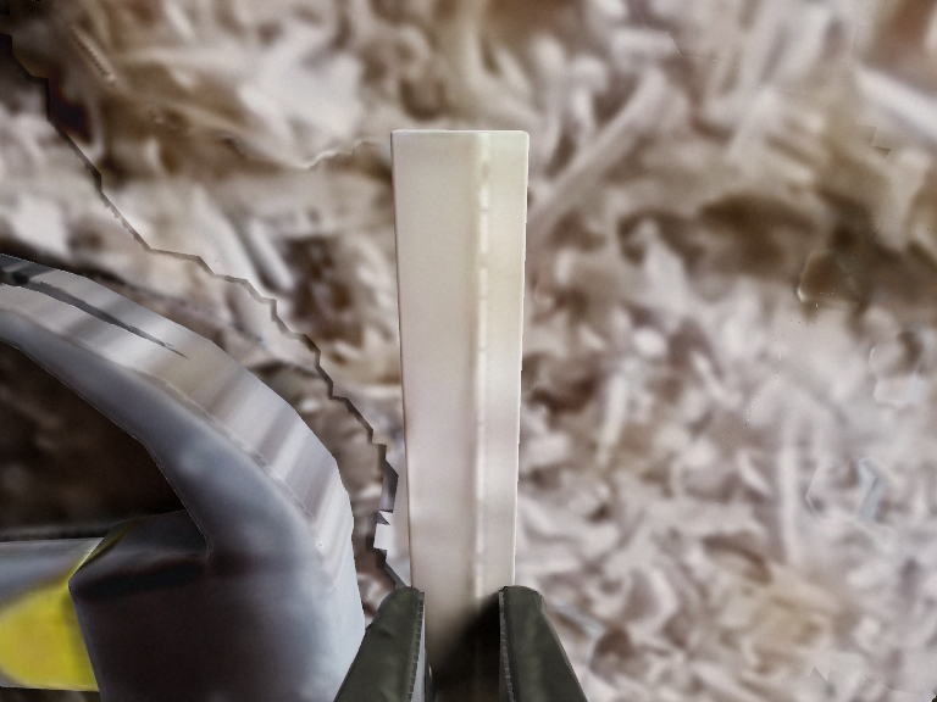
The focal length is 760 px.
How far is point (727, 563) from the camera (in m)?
0.16
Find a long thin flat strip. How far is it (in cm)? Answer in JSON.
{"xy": [478, 183], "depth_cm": 8.0}
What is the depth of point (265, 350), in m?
0.15
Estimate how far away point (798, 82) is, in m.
0.12
